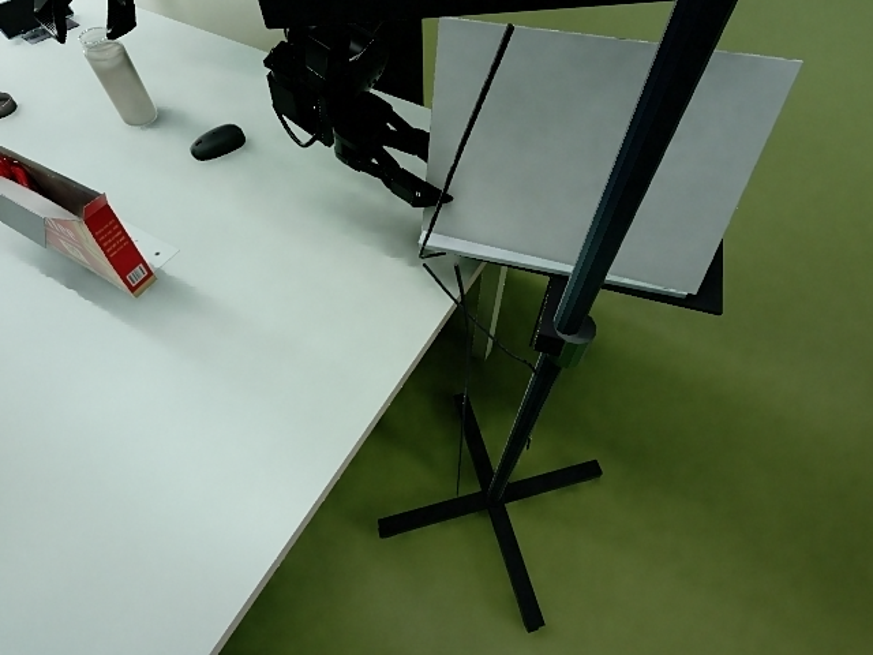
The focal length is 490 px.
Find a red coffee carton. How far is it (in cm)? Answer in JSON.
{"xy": [78, 229], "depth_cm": 67.2}
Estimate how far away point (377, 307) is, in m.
0.753
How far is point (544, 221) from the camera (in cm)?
61.1
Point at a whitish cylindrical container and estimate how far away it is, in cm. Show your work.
Location: (130, 98)
Edge pixels: (100, 85), (134, 67)
Size in the image = sqrt((134 - 100)^2 + (85 - 67)^2) = 38 px
Actual size: about 7.2 cm
Depth = focal length * actual size / size in the image = 490 * 7.2 / 38 = 92.8 cm
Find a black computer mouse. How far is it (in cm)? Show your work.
Location: (210, 146)
Edge pixels: (191, 155), (242, 130)
Size in the image = sqrt((242 - 191)^2 + (155 - 130)^2) = 57 px
Actual size: about 10.8 cm
Depth = focal length * actual size / size in the image = 490 * 10.8 / 57 = 92.8 cm
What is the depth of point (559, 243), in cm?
62.0
